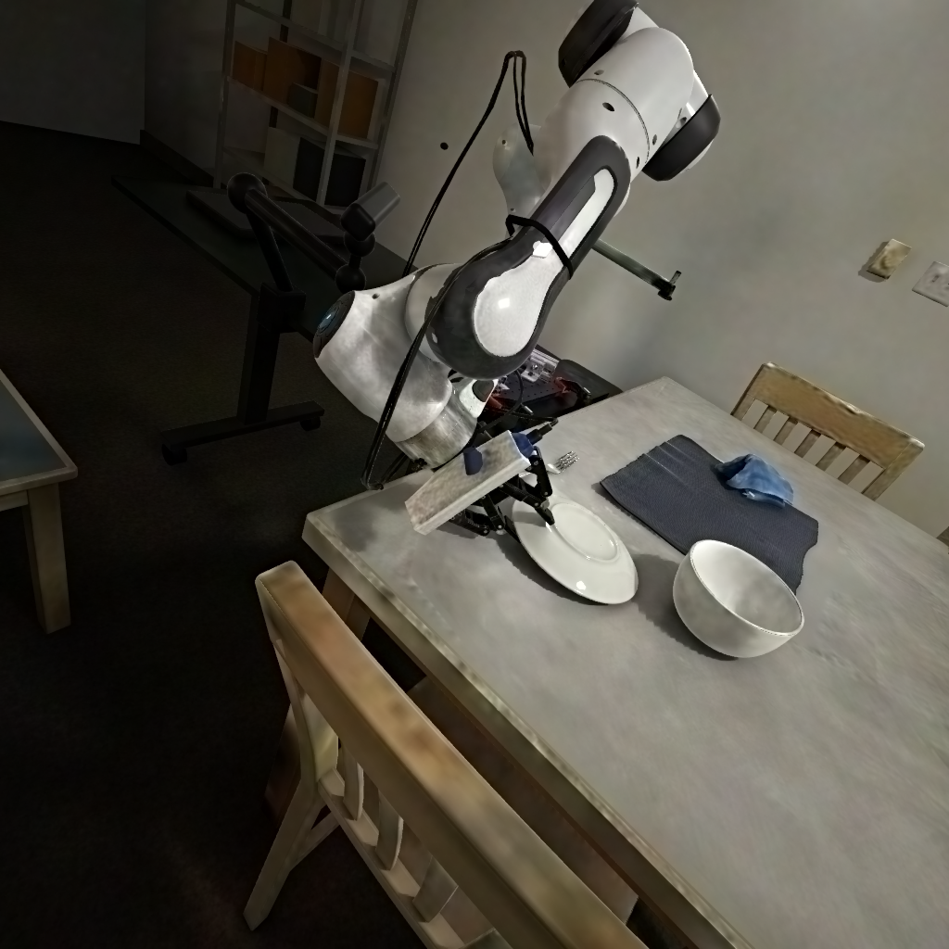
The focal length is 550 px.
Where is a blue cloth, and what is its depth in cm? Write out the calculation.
Pixel: (753, 468)
Edge pixels: (745, 497), (768, 464)
Apparent size = sqrt((768 - 745)**2 + (497 - 464)**2) = 40 px
Actual size ~ 8.2 cm
Distance = focal length * actual size / apparent size = 550 * 8.2 / 40 = 112.8 cm
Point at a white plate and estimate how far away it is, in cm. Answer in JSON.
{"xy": [577, 565], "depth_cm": 66.8}
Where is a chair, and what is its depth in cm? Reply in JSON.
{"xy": [778, 386], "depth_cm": 148.4}
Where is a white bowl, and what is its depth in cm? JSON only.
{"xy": [740, 612], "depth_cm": 74.4}
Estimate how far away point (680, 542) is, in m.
0.858
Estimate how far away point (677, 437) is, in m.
1.194
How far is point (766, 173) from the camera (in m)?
1.957
